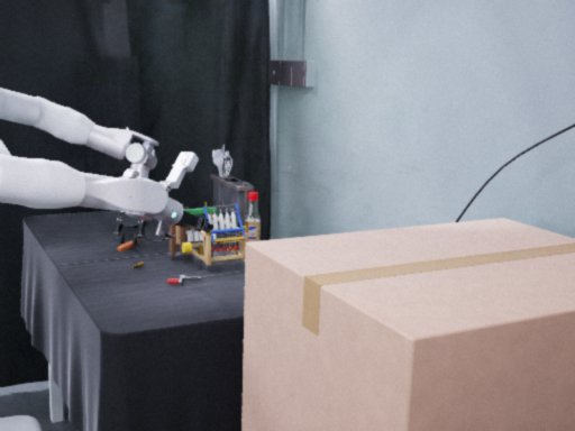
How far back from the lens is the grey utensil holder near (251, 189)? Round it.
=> Around 2.2 m.
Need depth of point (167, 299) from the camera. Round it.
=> Close to 1.7 m.
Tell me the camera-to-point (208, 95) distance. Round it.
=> 2.8 m or so.
